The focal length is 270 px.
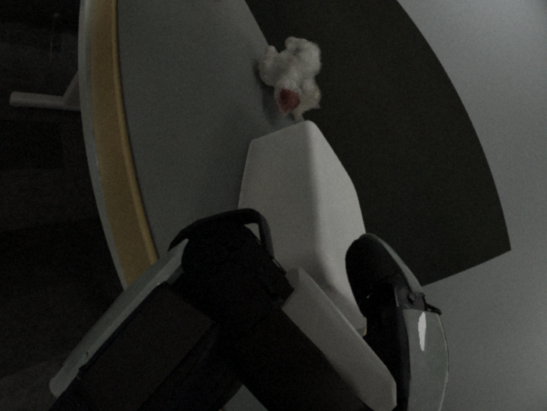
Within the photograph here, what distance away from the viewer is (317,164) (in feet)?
0.968

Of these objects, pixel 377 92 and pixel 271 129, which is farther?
pixel 377 92

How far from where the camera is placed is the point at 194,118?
291 millimetres

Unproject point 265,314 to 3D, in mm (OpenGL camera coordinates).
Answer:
(-1, -18, -41)

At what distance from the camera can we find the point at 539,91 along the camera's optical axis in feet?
2.830

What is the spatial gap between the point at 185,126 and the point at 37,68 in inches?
45.07

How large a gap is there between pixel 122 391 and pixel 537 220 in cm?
178.1

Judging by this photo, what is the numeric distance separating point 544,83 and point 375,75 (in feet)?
4.092

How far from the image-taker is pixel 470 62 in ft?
3.440

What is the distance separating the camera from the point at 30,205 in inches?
24.77

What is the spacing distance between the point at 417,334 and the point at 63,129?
1214mm

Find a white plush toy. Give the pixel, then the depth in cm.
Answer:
[301,83], 52.6 cm

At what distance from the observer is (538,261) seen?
96.8 centimetres

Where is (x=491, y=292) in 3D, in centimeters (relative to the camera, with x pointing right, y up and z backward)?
(126.9, -51.6, -112.4)

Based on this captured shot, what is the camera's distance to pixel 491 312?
1.123m

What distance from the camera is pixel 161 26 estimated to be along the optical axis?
0.951 ft

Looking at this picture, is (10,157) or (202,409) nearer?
(202,409)
